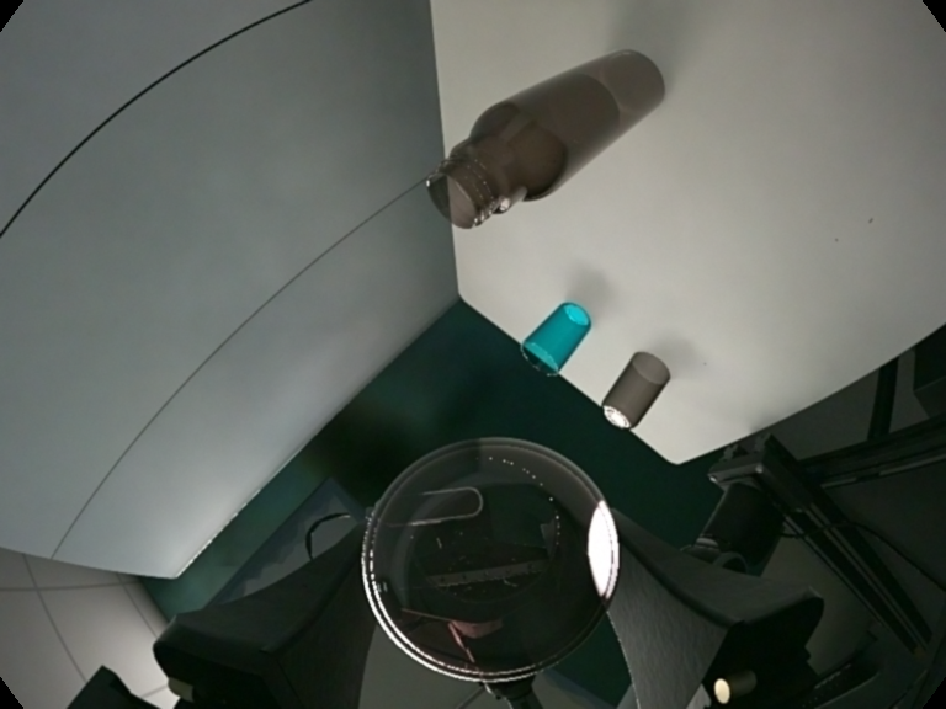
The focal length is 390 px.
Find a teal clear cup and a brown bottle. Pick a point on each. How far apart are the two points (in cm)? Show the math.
Teal clear cup: at (558, 347), depth ≈ 54.7 cm
Brown bottle: at (538, 154), depth ≈ 18.8 cm
Offset across the image ≈ 12.9 cm
Depth offset = 54.7 − 18.8 = 35.9 cm
Total distance = √(offset across the image² + depth offset²) = √(12.9² + 35.9²) = 38.1 cm
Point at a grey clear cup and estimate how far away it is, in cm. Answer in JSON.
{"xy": [643, 387], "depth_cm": 51.1}
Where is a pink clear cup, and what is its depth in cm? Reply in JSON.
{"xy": [440, 558], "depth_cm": 7.6}
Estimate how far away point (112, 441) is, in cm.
47.0
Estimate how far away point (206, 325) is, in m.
0.54
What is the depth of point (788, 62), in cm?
15.5
